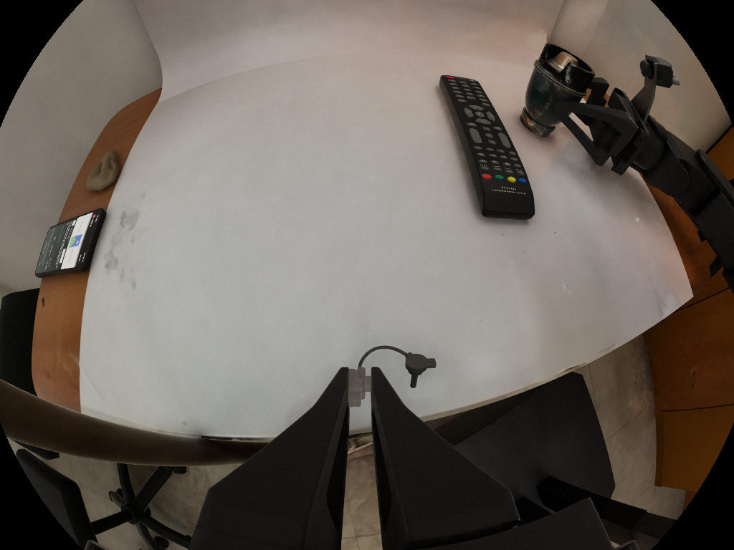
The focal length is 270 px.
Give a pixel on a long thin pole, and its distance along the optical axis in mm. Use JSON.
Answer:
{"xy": [125, 445], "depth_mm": 70}

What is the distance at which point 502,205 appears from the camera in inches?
7.17

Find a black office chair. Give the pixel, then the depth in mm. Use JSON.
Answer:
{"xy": [158, 485], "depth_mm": 536}

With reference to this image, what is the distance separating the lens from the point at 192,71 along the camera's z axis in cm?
28.0

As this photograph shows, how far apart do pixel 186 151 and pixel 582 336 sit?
1.314ft

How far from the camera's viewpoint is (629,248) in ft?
0.614

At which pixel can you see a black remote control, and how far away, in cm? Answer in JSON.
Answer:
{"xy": [491, 146], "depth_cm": 19.8}

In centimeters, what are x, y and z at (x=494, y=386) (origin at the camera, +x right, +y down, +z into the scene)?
(8.0, 7.0, 14.9)

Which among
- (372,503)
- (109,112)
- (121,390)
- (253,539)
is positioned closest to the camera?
(253,539)

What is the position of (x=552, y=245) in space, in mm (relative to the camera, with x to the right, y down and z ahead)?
(150, -24, 185)

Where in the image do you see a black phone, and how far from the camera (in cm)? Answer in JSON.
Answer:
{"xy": [82, 233], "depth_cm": 17.9}

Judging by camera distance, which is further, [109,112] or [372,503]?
[372,503]

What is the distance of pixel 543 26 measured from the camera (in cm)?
27.1

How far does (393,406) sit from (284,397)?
0.102 metres

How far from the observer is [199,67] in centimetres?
28.0

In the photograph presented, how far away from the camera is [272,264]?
0.177 metres

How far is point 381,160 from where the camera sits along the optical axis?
0.211 metres

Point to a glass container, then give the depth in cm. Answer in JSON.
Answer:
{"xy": [578, 79], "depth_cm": 14.9}

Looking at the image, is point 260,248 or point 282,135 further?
point 282,135

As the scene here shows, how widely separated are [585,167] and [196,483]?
1.325 m

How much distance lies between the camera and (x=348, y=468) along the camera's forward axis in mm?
719

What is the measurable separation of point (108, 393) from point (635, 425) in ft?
5.595
